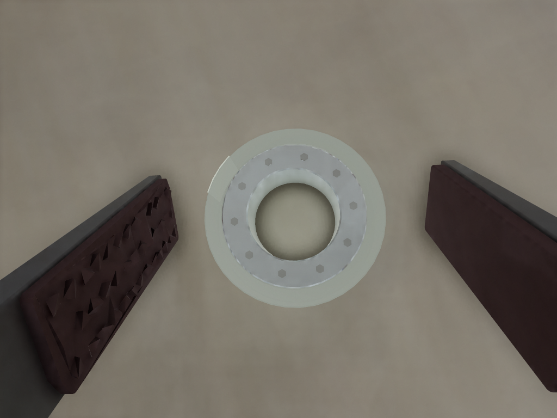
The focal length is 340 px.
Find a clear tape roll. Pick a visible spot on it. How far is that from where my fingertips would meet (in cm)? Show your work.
Where the fingertips would meet: at (298, 203), depth ≈ 9.8 cm
Clear tape roll: at (271, 158), depth ≈ 9.7 cm
Forward = object depth - fingertip depth = 9.7 - 9.8 = -0.1 cm
Right of the fingertips ≈ -0.8 cm
Down from the fingertips ≈ -1.3 cm
Straight-line distance = sqrt(forward^2 + right^2 + down^2) = sqrt((-0.1)^2 + (-0.8)^2 + (-1.3)^2) = 1.5 cm
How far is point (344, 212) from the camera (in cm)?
9.3
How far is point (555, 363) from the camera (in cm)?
4.8
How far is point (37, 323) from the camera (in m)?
0.049
